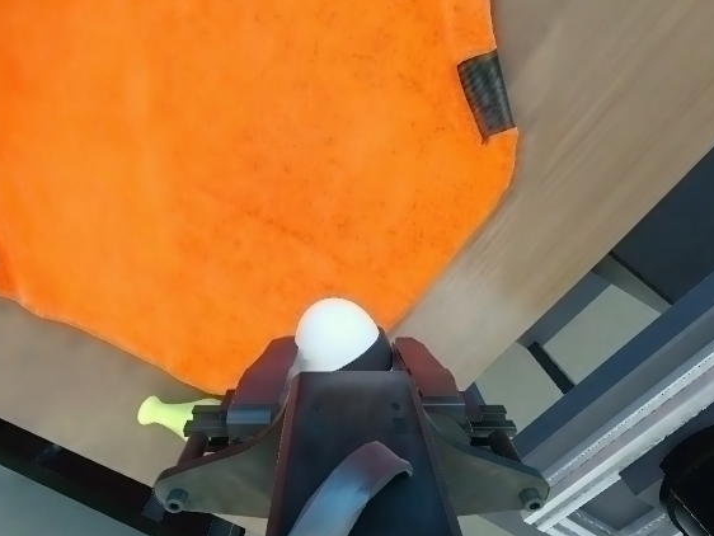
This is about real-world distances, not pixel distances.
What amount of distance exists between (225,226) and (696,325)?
28.8 cm

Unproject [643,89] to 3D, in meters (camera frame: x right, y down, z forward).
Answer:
(0.144, -0.090, 0.199)

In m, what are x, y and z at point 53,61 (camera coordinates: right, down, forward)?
(-0.155, -0.105, 0.179)

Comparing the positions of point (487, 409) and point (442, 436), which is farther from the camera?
point (487, 409)

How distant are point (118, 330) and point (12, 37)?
16.9cm

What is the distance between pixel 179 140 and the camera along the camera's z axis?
0.641 ft

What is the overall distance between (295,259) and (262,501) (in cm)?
14.5

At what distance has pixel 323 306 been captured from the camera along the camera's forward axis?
139mm

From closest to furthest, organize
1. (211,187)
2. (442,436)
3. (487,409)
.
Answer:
(442,436) → (487,409) → (211,187)

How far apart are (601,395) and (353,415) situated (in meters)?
0.250

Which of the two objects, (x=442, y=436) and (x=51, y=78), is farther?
(x=51, y=78)

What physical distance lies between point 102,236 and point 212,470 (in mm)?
185

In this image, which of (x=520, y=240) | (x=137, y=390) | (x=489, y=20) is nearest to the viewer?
(x=489, y=20)

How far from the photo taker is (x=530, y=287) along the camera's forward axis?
0.779 feet

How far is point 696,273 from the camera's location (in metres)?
0.506

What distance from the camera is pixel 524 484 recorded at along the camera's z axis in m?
0.096

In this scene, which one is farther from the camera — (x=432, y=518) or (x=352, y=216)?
(x=352, y=216)

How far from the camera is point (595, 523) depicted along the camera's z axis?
286 millimetres

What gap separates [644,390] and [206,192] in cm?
30.2

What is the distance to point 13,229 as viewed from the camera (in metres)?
0.209

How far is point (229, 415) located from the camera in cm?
10.2

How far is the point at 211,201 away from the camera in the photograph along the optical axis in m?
0.208

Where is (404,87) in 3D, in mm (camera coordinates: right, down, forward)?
(23, -92, 191)
